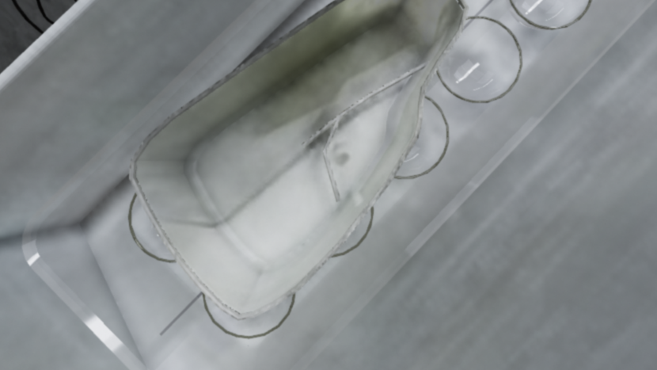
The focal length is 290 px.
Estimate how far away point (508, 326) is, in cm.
11.5
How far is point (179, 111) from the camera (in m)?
0.110
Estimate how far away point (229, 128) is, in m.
0.135
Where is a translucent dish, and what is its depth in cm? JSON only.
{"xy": [291, 200], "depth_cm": 13.4}
